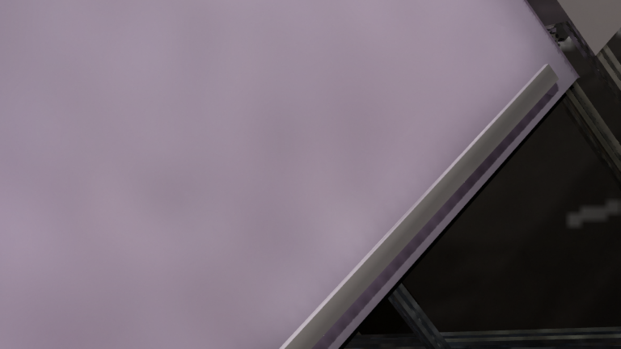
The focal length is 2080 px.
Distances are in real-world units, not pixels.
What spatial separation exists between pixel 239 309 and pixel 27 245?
329 millimetres

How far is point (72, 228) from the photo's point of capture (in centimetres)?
273.5

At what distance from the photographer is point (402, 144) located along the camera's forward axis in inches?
119.44

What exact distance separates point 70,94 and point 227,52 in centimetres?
25.2

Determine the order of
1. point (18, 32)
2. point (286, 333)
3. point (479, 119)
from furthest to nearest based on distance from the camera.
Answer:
1. point (479, 119)
2. point (286, 333)
3. point (18, 32)

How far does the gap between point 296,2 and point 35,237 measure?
1.745ft

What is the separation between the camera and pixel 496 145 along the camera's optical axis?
3114mm

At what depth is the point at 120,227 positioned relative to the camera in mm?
2774

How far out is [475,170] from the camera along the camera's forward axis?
3102 millimetres

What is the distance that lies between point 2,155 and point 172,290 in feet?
0.993

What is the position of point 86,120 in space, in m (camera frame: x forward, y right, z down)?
(2.759, -0.297, -0.071)

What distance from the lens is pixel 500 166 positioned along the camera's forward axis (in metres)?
3.132

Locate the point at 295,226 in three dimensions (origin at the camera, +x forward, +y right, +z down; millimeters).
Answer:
(2923, -21, 73)

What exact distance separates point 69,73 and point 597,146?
0.928 metres

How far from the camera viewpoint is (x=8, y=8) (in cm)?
271.1

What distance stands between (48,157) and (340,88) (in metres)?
0.475

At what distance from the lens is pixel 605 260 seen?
4301mm

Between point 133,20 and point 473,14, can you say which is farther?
point 473,14

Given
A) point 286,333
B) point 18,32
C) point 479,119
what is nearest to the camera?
point 18,32

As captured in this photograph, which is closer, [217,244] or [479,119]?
[217,244]

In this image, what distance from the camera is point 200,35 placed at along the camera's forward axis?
286.5 centimetres

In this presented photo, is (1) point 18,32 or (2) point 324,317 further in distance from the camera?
(2) point 324,317

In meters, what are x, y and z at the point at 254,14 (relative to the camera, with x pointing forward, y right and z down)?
(2.915, -0.079, -0.223)
